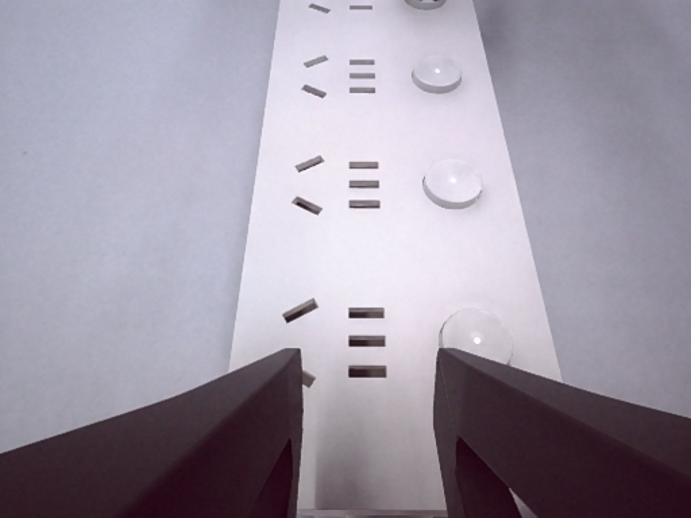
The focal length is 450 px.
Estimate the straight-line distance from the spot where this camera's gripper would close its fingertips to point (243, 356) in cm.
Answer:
3.1

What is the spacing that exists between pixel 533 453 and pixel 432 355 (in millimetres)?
55

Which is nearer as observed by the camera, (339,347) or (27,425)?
(339,347)

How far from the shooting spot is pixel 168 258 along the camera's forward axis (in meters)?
0.140

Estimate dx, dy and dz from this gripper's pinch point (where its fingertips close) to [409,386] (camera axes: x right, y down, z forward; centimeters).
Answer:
(0.9, 0.5, 1.5)

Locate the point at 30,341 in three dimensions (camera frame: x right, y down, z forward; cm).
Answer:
(-8.8, 2.3, 12.6)

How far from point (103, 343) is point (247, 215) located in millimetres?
57

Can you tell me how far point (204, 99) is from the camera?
0.579 feet

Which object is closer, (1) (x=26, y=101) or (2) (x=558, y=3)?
(1) (x=26, y=101)

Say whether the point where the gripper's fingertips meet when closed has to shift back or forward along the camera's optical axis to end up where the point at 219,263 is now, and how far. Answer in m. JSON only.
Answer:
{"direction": "forward", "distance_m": 0.065}

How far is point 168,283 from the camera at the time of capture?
135mm

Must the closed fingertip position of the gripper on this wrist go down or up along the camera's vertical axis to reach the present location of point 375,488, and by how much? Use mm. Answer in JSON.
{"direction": "down", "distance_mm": 20}

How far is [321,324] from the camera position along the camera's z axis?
96 millimetres

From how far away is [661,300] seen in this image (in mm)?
132

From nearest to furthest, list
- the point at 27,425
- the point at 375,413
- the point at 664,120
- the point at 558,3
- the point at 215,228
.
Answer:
the point at 375,413 → the point at 27,425 → the point at 215,228 → the point at 664,120 → the point at 558,3

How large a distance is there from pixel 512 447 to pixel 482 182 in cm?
8.2

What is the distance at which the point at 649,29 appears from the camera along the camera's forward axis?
0.649 feet

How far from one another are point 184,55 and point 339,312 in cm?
15.0

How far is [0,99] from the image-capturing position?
17.7cm

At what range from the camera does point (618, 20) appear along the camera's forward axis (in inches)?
7.91

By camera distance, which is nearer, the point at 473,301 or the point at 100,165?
the point at 473,301

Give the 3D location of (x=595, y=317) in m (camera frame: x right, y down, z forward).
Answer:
(0.072, 0.017, 0.129)

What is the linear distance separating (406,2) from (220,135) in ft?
0.265

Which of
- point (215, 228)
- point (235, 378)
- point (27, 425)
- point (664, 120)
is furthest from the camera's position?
point (664, 120)

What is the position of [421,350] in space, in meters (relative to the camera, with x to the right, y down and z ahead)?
(0.016, 0.019, 0.093)

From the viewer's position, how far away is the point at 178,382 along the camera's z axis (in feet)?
0.395

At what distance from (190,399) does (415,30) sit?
0.145m
